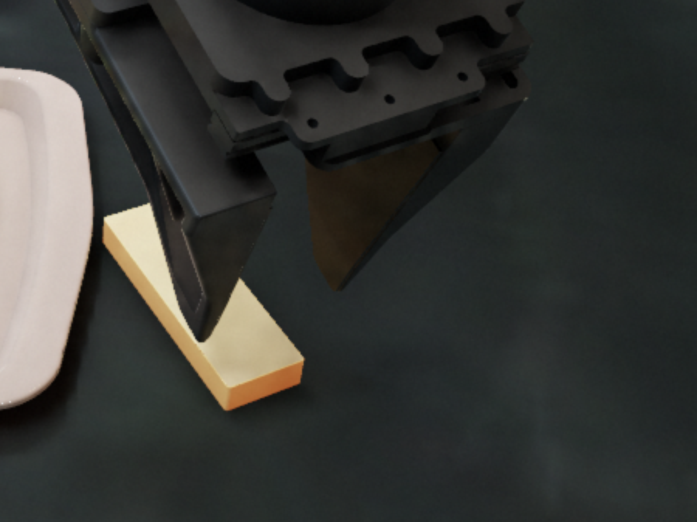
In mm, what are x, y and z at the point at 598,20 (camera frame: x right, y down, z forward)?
(94, -91, 575)

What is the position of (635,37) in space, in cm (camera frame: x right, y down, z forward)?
(10.7, -8.4, 57.0)

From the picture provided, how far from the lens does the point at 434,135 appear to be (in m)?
0.341

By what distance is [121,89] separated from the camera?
324mm

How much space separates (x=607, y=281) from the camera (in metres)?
0.467

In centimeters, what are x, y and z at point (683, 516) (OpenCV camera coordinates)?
(8.6, 6.6, 40.3)

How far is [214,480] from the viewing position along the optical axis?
388mm

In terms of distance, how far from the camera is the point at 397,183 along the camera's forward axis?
371mm

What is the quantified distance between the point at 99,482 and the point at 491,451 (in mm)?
105

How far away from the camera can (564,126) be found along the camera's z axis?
52.2cm

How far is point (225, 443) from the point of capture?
15.64 inches

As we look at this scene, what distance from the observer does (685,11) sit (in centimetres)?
58.8

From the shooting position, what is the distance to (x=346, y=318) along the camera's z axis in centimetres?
43.8

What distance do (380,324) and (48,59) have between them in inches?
6.35
